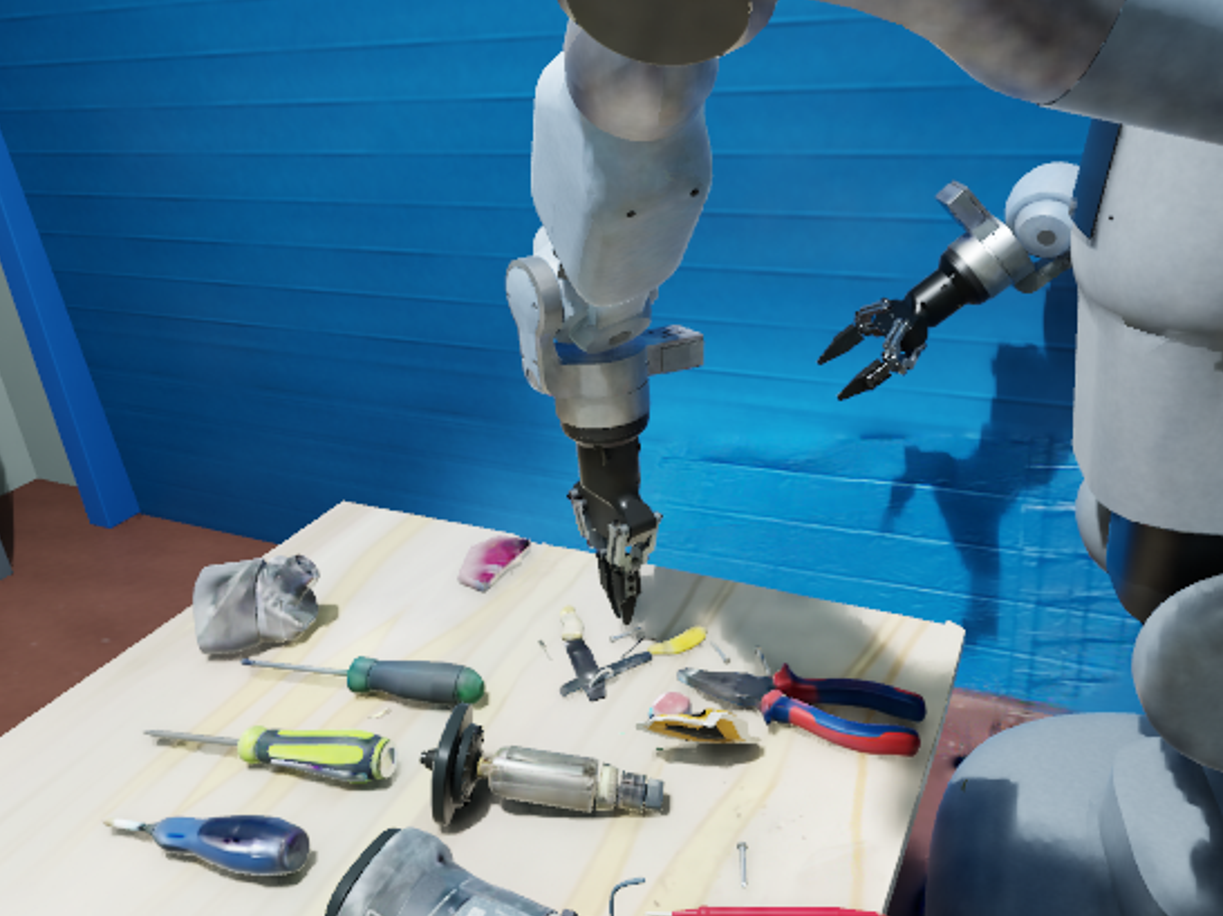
How wide is the grey housing at 278,601 where the fingers would close on it (cm)? Just the number.

7.3

what length is the grey housing at 278,601
In cm, please. Just the number.

10.4

From where this photo was taken, how far away is the grey housing at 278,601 (cm)? Just the number.

84.4

Let me check the distance from the grey housing at 278,601 to the blue handled screwdriver at 265,838. In cm, please. Just the number.

26.6

